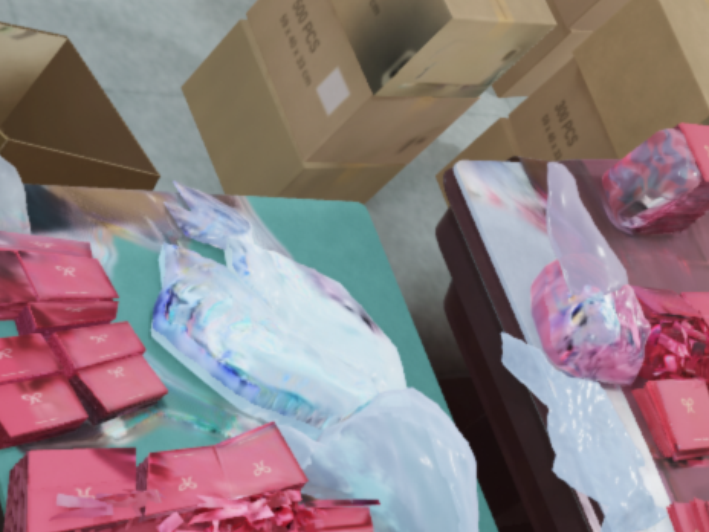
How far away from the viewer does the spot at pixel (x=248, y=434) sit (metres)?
2.93

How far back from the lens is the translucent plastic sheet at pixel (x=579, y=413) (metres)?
3.23

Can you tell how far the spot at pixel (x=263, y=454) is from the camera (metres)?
2.92

